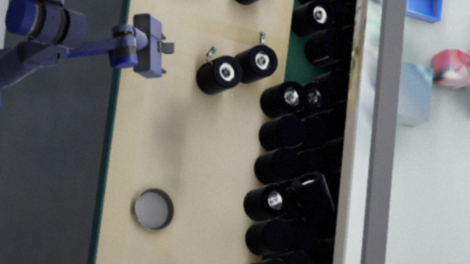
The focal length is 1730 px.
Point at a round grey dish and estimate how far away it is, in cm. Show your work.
Location: (153, 210)
Edges: (154, 187), (154, 230)
Size in the image = 230 − 187 = 43 px
Physical size ≈ 10.9 cm
Distance = focal length × physical size / size in the image = 1730 × 10.9 / 43 = 438.5 cm
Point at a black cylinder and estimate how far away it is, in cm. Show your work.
Location: (281, 132)
Edges: (259, 141), (304, 126)
Size in the image = √((304 − 259)² + (141 − 126)²) = 47 px
Physical size ≈ 13.0 cm
Distance = focal length × physical size / size in the image = 1730 × 13.0 / 47 = 478.5 cm
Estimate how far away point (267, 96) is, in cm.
464.4
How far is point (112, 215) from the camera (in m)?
4.407
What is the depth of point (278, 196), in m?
4.542
